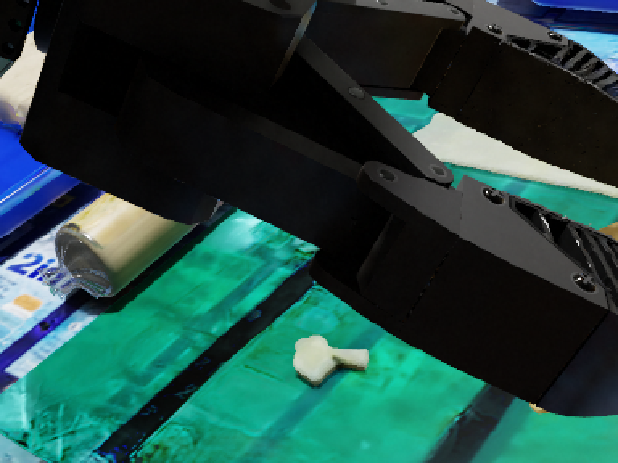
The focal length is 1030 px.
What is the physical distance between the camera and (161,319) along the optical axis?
49.5 centimetres

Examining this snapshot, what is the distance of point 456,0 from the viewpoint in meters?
0.279

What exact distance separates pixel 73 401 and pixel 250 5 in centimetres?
31.0

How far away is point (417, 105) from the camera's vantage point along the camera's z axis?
1.969 feet

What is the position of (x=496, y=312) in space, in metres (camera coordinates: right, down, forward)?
(0.034, 0.015, 0.192)

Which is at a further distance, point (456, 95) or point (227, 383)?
point (227, 383)

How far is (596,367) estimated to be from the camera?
19.4 centimetres

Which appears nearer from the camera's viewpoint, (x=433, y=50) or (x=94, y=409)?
(x=433, y=50)

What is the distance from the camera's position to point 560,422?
1.262 ft

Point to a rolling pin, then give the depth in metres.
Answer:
[108,245], 0.498 metres

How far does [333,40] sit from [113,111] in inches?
2.65

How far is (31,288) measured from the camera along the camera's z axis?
54.7cm

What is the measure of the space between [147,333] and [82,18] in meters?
0.305

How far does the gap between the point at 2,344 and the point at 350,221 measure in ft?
1.171

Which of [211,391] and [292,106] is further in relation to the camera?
[211,391]

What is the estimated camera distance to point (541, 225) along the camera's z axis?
0.201 m

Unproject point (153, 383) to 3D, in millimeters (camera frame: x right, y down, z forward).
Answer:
(-68, 67, 458)

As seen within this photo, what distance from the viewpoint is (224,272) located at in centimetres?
51.4

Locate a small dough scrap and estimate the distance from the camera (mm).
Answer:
(319, 360), 435 mm
